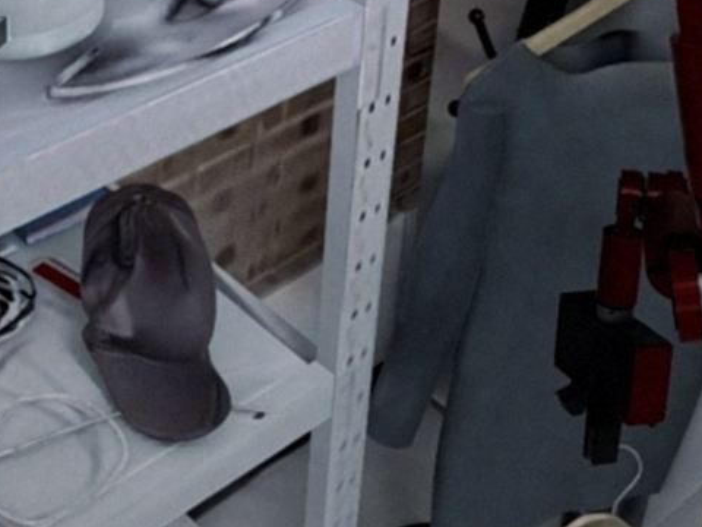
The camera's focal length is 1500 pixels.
1. Would a 0.086 m slot accommodate the grey baseball cap at (155,230) widthwise?
no
